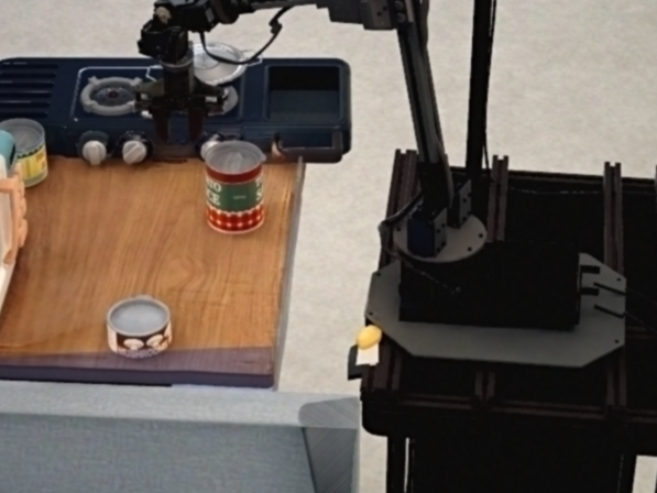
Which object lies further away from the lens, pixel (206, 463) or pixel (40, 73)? pixel (40, 73)
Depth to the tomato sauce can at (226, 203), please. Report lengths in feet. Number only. 7.2
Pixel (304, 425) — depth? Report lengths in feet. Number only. 5.8
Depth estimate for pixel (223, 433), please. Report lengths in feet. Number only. 6.1
